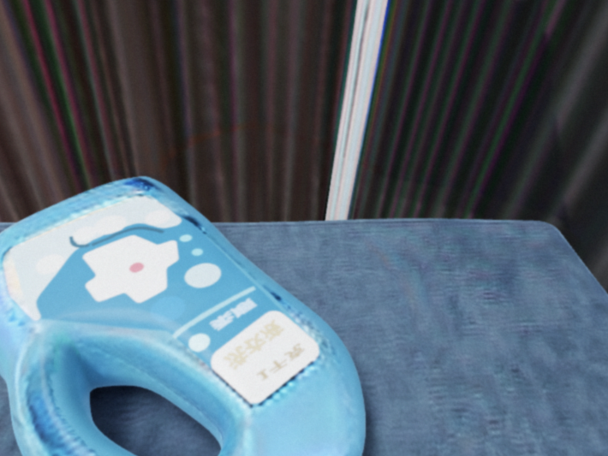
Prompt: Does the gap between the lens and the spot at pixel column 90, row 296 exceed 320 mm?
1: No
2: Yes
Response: 1

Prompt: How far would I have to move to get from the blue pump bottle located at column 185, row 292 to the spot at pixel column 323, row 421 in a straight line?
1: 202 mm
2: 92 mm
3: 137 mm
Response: 2

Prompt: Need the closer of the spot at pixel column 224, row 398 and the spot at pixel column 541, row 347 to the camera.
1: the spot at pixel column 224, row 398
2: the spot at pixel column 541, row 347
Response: 1

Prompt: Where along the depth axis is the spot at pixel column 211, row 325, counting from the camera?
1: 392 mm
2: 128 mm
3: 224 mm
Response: 3

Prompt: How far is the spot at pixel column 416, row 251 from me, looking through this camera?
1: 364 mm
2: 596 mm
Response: 1

